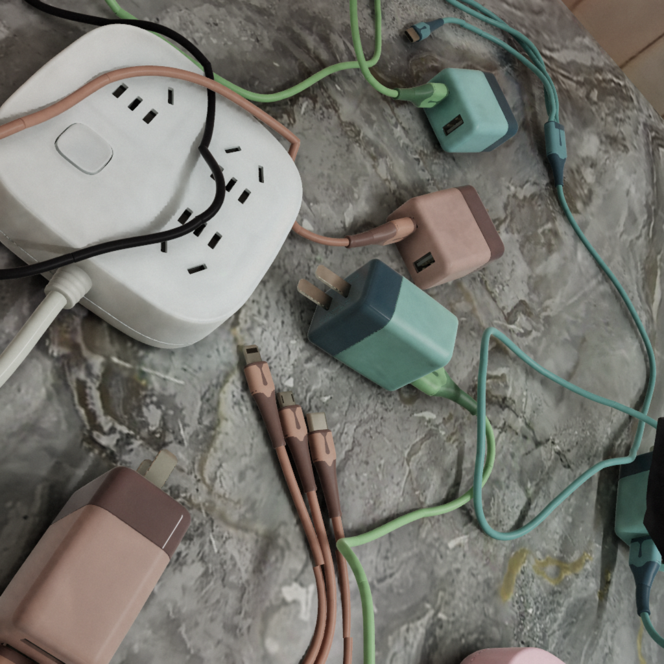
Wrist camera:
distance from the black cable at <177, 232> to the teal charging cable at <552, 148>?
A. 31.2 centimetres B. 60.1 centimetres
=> A
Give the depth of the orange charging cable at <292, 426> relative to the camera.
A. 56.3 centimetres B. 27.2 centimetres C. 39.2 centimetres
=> B
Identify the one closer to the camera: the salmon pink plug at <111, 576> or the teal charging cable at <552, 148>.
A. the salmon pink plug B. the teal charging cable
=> A
